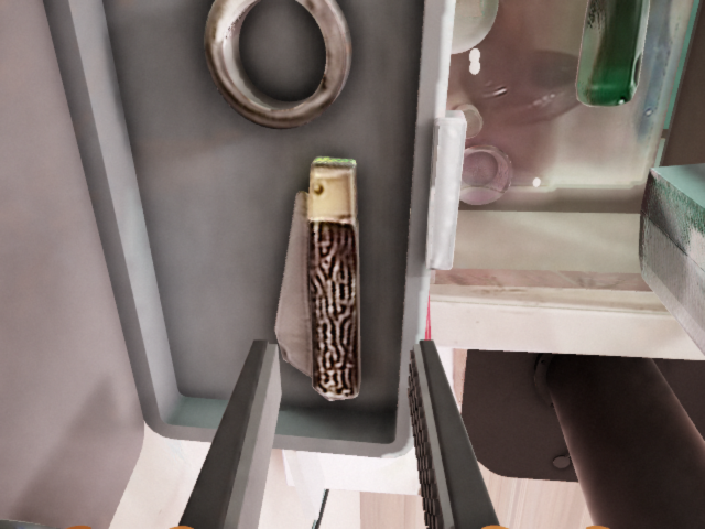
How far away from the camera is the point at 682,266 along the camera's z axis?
0.218 metres

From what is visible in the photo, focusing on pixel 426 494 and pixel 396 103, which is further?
pixel 396 103

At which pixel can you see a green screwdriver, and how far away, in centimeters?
(610, 77), 21.1 centimeters

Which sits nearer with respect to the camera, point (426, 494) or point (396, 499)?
point (426, 494)

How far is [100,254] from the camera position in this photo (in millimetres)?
190

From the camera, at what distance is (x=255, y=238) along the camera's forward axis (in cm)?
20.3

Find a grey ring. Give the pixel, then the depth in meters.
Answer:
(339, 40), 0.153 meters

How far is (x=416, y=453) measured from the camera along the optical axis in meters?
0.144

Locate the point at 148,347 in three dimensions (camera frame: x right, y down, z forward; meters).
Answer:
(-0.082, 0.033, 0.213)

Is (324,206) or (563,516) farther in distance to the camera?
(563,516)

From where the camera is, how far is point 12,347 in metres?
0.139

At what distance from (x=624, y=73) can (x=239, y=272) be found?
0.561ft

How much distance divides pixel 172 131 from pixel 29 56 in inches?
1.92

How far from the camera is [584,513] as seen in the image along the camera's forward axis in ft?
5.076

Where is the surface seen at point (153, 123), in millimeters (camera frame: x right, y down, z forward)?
(-70, -49, 187)

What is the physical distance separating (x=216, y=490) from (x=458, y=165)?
0.358 feet

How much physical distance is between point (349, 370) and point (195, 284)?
0.234ft

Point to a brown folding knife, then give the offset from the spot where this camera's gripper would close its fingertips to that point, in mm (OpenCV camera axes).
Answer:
(313,348), offset (-13, 1, 44)

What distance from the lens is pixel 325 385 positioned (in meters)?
0.218

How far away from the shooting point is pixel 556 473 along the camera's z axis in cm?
94.7
